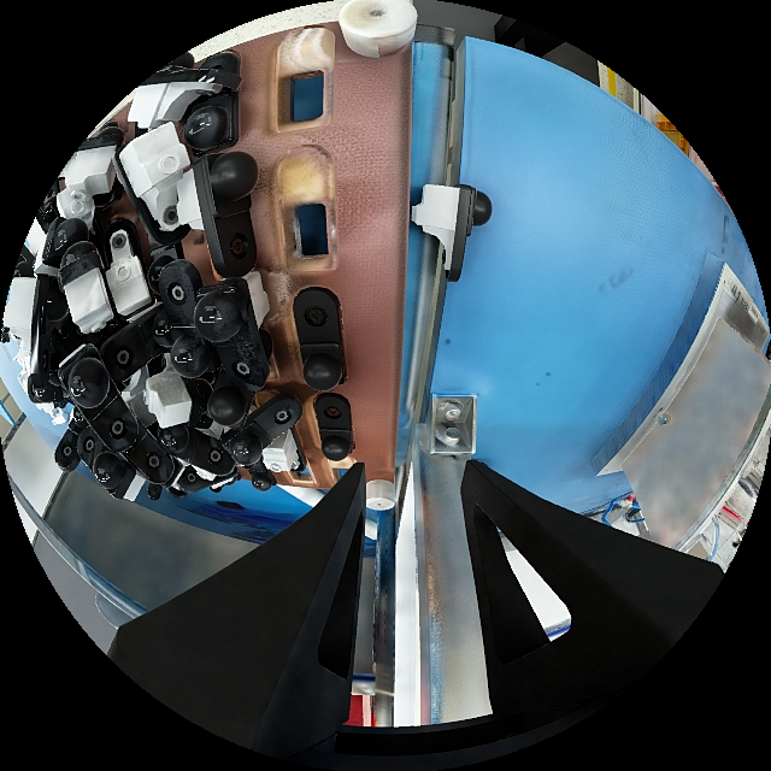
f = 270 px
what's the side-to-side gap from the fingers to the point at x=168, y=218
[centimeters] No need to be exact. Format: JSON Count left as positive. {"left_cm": 10}
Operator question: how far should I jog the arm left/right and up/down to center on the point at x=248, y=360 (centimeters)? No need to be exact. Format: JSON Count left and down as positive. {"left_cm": 7, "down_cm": -3}
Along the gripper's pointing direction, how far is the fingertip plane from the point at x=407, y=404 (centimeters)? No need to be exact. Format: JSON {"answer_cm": 13}
